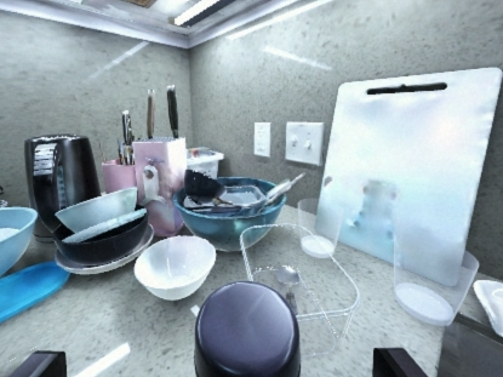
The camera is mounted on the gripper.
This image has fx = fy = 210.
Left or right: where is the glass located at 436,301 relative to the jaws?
Right.
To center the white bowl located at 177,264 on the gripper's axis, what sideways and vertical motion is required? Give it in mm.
103 millimetres to the left and 148 millimetres down.
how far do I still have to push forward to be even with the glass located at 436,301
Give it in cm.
20.9 centimetres.
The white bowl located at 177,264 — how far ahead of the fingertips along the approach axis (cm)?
32.2 centimetres.
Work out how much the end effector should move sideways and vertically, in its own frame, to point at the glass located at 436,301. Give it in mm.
273 millimetres to the right and 137 millimetres down.
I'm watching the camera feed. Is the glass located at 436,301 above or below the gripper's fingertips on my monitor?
Above.
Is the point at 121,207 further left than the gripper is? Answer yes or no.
Yes.
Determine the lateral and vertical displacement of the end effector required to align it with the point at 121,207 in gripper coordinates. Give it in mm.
220 millimetres to the left and 49 millimetres down.
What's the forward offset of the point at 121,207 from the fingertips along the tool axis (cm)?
34.9 centimetres.
